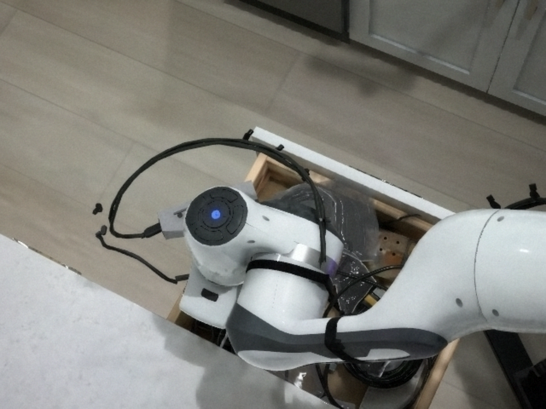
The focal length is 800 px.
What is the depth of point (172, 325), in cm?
113.6
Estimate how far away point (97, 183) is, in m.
2.262
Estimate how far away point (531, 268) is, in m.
0.656
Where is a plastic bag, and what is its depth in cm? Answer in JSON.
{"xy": [347, 205], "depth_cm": 127.2}
